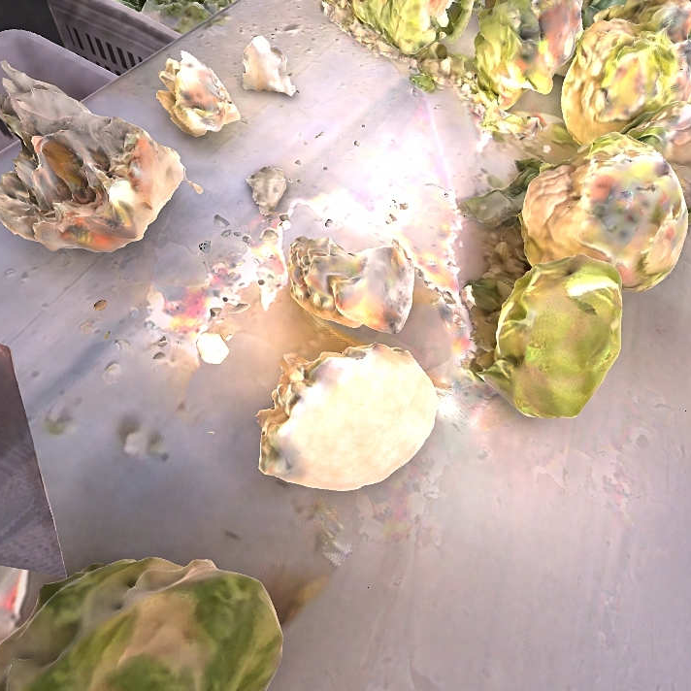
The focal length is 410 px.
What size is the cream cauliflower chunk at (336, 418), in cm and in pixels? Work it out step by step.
Physical span: about 12.0 cm
Edges: (262, 428), (437, 406)
Span in the image = sqrt((437 - 262)^2 + (428 - 406)^2) = 176 px
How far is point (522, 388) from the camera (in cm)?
37.5
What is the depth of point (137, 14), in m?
0.578
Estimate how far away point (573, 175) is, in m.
0.411
